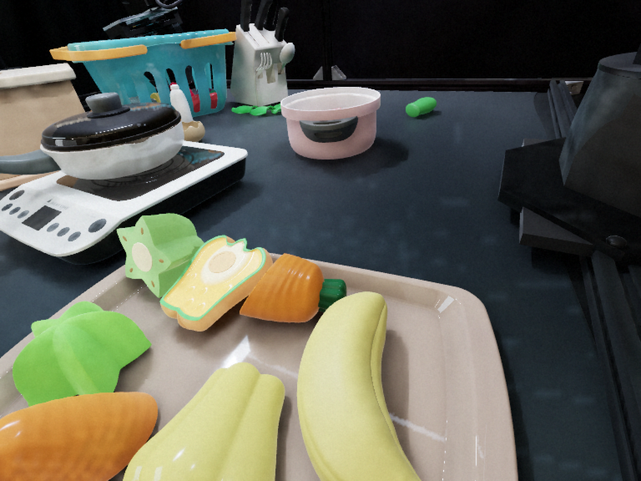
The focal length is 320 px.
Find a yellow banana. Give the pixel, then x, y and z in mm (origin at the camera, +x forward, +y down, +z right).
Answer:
[353, 443], at (94, 59, 10)

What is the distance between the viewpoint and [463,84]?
2.001 ft

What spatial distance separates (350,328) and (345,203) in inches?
6.70

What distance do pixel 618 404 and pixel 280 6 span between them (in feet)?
2.75

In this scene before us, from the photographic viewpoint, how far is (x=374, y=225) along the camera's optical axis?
25.0 cm

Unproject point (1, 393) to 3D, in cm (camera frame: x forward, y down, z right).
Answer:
(14.4, 6.8, -14.2)

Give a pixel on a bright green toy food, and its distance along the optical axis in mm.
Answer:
[83,363], 131 mm

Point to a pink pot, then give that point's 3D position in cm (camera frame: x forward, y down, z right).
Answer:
(304,129), at (33.9, -11.7, -1.7)

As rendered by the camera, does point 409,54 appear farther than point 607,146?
Yes

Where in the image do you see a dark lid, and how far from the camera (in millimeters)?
[104,124], 257 millimeters

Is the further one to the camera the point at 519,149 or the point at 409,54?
the point at 409,54

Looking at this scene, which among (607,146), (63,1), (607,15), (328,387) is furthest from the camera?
(63,1)

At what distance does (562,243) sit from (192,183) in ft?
0.85

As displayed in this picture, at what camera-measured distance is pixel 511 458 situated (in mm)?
106

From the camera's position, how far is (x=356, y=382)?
0.352 feet

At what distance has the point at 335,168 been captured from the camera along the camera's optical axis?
13.77 inches

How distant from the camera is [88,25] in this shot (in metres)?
0.81

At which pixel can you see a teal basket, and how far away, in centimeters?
(119, 72), 48.5 centimeters

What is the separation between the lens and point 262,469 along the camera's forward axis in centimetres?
10.4

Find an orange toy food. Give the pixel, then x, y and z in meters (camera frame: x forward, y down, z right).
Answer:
[295, 286], at (0.152, 0.021, -0.012)

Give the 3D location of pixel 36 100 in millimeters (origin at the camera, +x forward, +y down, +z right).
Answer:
(358, -155, -314)

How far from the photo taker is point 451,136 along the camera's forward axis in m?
0.41

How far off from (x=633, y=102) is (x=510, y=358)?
0.522 feet
